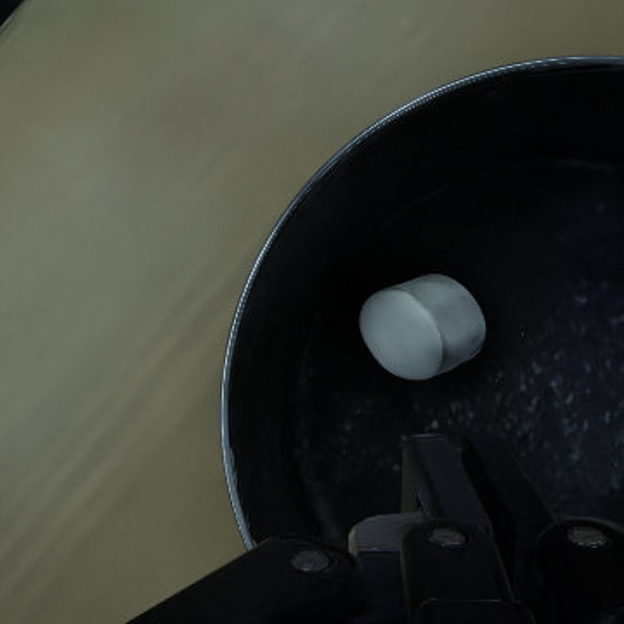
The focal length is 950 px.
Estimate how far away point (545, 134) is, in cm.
27.1
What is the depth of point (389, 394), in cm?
29.4
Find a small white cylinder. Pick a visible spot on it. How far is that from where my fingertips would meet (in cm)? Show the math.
Where the fingertips would meet: pixel (450, 488), depth ≈ 16.7 cm
Small white cylinder: pixel (446, 314), depth ≈ 26.4 cm
Ahead = object depth − fingertip depth = 26.4 − 16.7 = 9.7 cm
Right of the fingertips ≈ 1.7 cm
Down from the fingertips ≈ -3.0 cm
Total distance = √(ahead² + right² + down²) = √(9.7² + 1.7² + (-3.0)²) = 10.3 cm
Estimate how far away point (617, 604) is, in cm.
10.5
